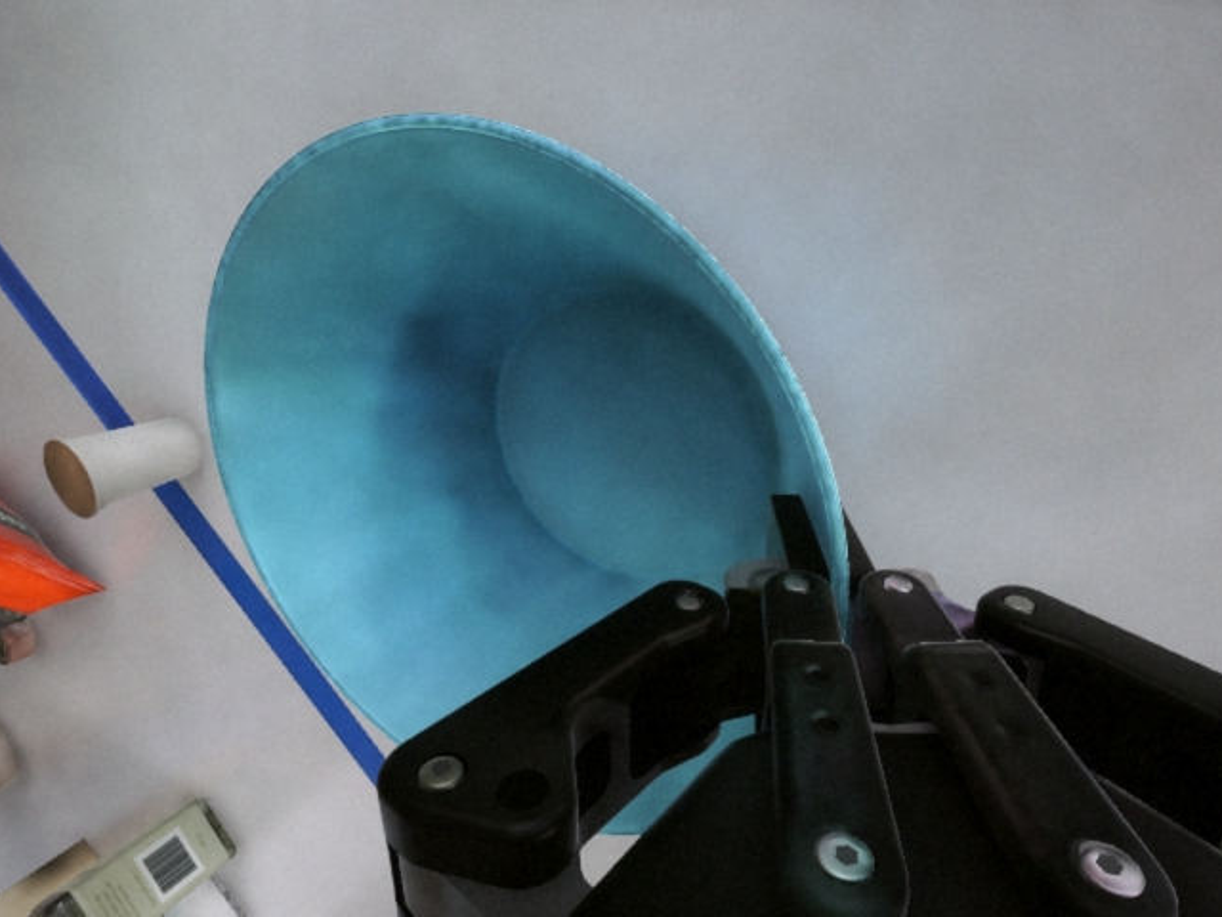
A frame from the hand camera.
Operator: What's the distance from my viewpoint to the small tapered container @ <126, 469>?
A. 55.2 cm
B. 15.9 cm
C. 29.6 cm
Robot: C
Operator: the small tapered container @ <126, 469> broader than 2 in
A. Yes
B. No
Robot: B
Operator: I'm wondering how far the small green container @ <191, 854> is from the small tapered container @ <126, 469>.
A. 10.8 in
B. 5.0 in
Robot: A
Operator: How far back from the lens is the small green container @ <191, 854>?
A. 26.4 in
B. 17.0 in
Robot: B
